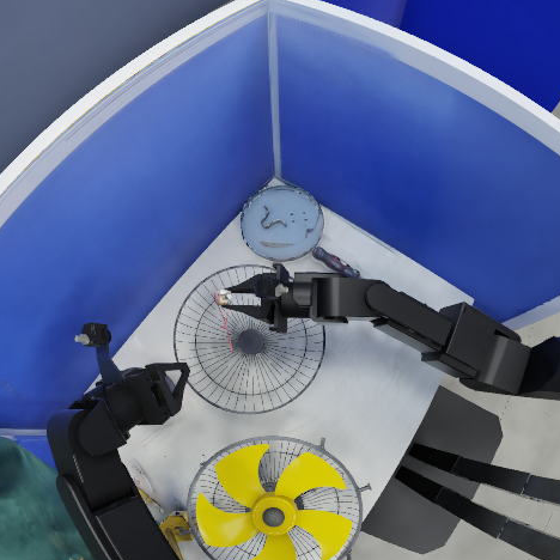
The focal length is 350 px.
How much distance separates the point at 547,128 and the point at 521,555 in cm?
192.7

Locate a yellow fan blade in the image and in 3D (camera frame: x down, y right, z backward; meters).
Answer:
(279,547), at (0.462, -0.010, -0.478)

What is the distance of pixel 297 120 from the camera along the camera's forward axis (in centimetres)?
61.5

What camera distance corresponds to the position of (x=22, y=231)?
0.334 m

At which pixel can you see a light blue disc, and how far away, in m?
(293,210), 0.820 m

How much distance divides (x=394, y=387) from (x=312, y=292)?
334 millimetres

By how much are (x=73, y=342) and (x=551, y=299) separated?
921 mm

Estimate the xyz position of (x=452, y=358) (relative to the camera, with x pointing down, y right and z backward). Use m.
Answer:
(0.126, 0.263, -0.481)

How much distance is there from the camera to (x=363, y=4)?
667mm

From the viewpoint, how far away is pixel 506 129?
0.359 metres

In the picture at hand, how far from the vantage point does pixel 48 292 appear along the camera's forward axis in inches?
16.97

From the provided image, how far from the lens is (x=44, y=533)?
12.62 inches

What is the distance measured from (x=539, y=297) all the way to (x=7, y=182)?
88.4cm

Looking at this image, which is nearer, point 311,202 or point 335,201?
point 335,201

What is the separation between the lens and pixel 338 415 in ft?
2.187

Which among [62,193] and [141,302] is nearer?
[62,193]

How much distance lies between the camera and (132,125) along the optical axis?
0.385m

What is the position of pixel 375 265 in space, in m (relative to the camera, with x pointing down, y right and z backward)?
(-0.033, 0.217, -0.773)

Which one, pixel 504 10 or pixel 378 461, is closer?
pixel 378 461
